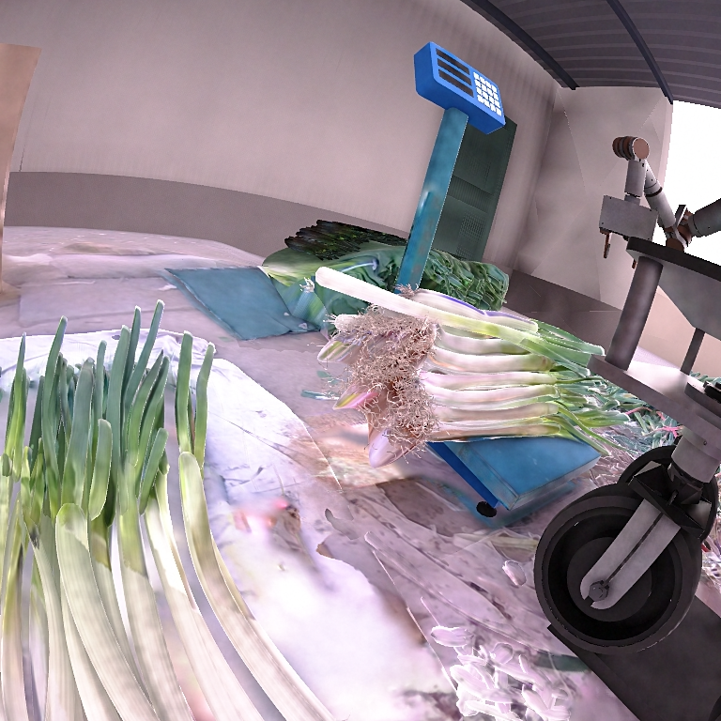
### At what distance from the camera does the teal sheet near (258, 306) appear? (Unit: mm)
1120 mm

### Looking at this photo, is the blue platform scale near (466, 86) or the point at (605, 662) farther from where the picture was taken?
the blue platform scale near (466, 86)

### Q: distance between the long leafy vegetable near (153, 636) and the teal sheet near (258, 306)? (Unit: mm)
1038 mm

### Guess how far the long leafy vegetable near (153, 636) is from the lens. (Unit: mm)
166 mm

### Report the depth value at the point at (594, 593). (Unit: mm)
230 mm

